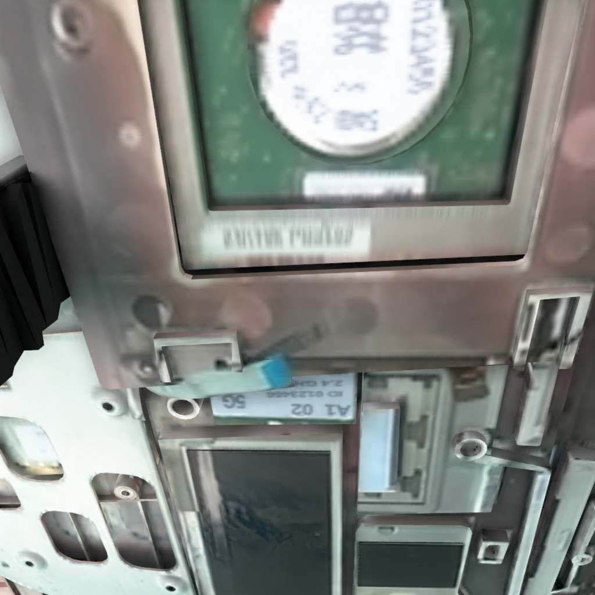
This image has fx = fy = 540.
Looking through the camera, point (47, 588) is about 15 centimeters away.
The z-distance from the camera to point (132, 56) is 7 centimeters.
Along the depth axis, point (186, 594) lies beyond point (525, 0) by 8 centimeters.
Point (472, 268) has a depth from the camera of 8 centimeters.
For point (114, 418) versus point (336, 113), closer to the camera is point (336, 113).
